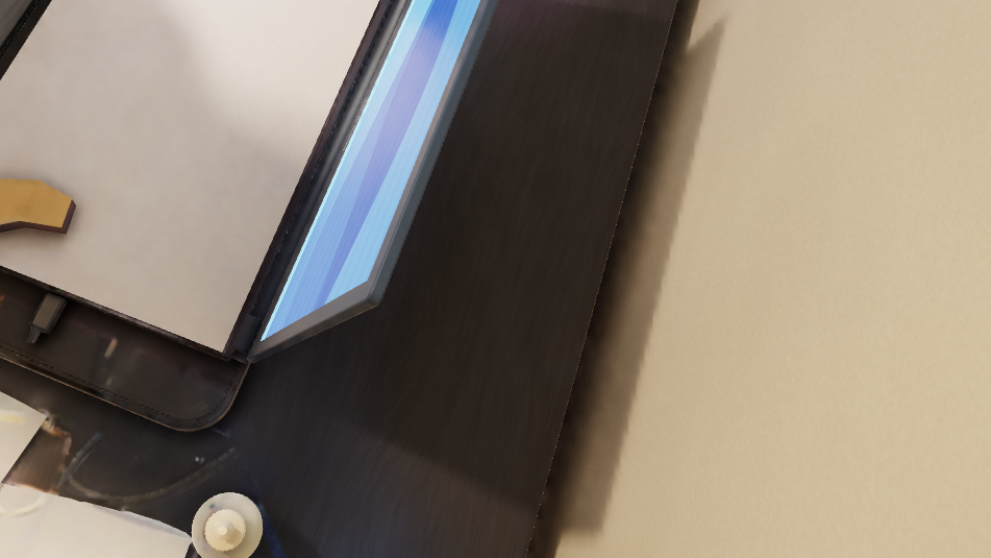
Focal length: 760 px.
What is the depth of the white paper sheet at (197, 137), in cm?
52.1
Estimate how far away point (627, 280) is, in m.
0.64
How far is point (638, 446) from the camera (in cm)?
49.5
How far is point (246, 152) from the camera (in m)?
0.53
